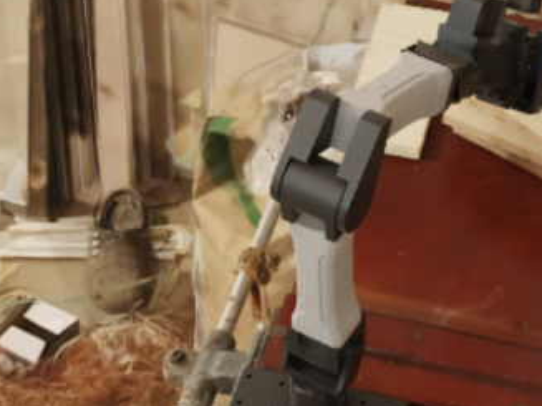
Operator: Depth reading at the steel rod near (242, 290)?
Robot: 7.9 ft.
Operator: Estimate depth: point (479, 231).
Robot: 7.9 ft.
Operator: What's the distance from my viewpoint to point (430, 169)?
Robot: 8.1 ft.
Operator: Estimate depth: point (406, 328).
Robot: 7.5 ft.
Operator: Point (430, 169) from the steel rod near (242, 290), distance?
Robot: 1.0 ft.
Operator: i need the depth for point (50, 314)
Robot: 11.4 ft.
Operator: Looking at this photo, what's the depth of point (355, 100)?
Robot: 6.3 ft.
